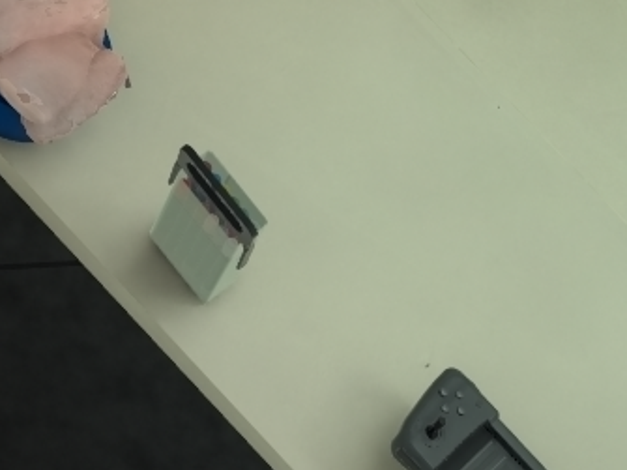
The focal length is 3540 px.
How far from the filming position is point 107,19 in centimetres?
254.2

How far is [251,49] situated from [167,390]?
2.606ft

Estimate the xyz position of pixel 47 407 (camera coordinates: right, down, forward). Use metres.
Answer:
(-0.251, 0.162, 3.349)

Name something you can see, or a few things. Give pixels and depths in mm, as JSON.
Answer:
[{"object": "pink towel", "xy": [4, 2], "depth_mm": 2495}, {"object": "marker pen case", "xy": [208, 244], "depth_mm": 2460}]

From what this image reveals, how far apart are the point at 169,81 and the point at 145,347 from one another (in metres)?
0.824

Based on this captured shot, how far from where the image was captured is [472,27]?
278.3cm

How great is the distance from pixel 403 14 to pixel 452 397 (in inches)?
14.44

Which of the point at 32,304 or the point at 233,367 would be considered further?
the point at 32,304

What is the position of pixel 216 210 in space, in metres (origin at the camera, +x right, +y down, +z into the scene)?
(-0.066, -0.017, 2.413)

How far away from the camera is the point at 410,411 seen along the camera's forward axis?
2.528 meters

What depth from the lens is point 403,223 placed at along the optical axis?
266.6 centimetres

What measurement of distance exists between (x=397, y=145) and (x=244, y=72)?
13.2cm

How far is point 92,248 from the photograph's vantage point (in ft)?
8.326

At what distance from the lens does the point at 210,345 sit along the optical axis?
2542 mm

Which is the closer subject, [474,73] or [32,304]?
[474,73]

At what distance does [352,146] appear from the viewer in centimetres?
267.8

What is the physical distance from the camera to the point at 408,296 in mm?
2637

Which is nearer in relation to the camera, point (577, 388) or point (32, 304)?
point (577, 388)
